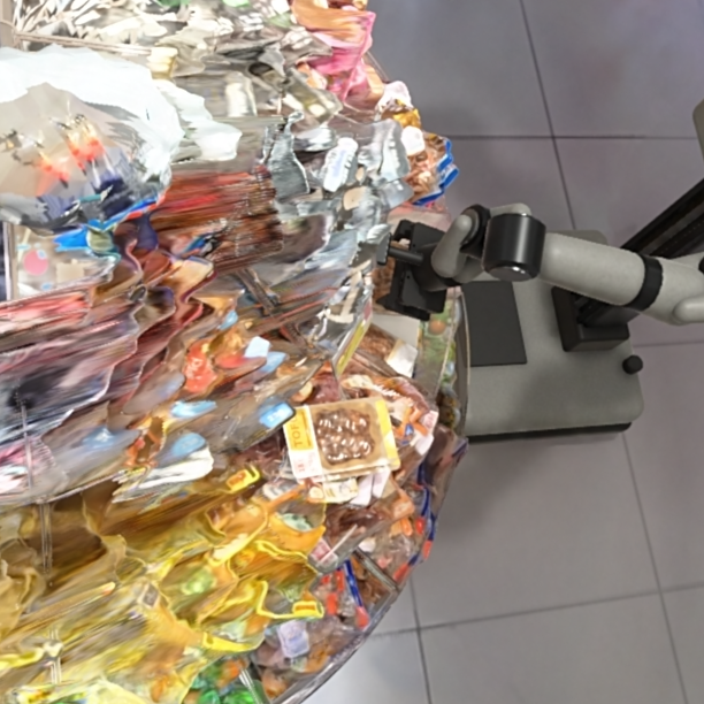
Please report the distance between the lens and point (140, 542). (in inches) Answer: 37.7 inches.
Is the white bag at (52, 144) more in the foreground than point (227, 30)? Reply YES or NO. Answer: YES.
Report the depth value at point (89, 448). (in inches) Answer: 29.9 inches.
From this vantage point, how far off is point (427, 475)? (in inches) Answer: 54.8 inches.
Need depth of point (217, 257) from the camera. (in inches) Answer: 30.9 inches.
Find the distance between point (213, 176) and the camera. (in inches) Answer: 29.1 inches.
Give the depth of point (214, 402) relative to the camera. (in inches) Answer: 30.9 inches.
